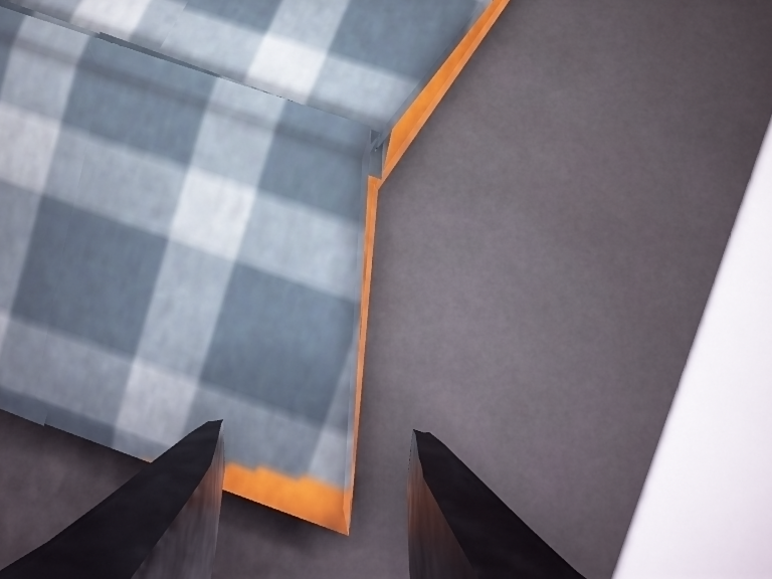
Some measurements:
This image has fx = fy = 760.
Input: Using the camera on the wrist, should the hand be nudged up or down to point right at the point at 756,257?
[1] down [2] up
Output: 2
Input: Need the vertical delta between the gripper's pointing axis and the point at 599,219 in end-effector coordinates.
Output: up: 0.8 inches
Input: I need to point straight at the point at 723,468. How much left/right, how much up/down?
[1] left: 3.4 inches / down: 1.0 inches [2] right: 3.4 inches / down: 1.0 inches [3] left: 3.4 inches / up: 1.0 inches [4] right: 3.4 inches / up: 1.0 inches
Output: 2
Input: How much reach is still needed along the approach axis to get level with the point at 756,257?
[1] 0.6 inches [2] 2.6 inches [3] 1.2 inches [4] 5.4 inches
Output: 2
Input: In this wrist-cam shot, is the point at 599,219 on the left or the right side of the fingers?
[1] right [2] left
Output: 1
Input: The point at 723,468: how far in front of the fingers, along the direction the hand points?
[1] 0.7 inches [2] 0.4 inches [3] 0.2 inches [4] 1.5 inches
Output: 4
